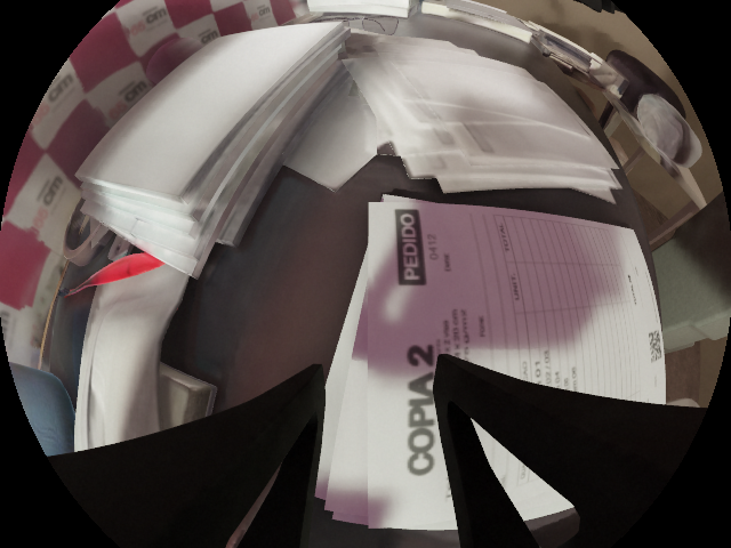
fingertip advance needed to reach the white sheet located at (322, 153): 8 cm
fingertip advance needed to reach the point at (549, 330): 2 cm
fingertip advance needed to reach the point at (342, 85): 14 cm
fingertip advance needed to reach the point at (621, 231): 5 cm
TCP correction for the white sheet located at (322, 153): left by 3 cm, then up by 8 cm
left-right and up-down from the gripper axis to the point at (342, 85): left by 2 cm, then up by 15 cm
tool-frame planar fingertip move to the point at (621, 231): right by 17 cm, then up by 5 cm
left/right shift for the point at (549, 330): right by 8 cm
